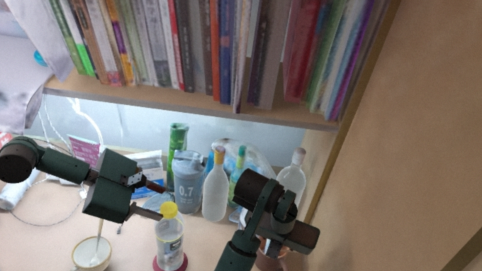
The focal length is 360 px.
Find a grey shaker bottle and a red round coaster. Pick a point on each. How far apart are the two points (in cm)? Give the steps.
Grey shaker bottle: at (188, 188), depth: about 103.2 cm
Red round coaster: at (184, 264), depth: about 99.3 cm
Difference across the image: about 20.6 cm
Depth difference = 103.2 - 99.3 = 3.9 cm
Straight-line distance = sqrt(difference across the image^2 + depth difference^2) = sqrt(20.6^2 + 3.9^2) = 21.0 cm
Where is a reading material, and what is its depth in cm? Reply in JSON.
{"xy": [54, 45], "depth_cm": 73.5}
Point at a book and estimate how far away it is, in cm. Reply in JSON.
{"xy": [130, 30], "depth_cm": 70.4}
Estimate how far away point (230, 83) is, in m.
0.746
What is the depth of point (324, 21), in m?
0.689
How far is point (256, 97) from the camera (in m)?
0.768
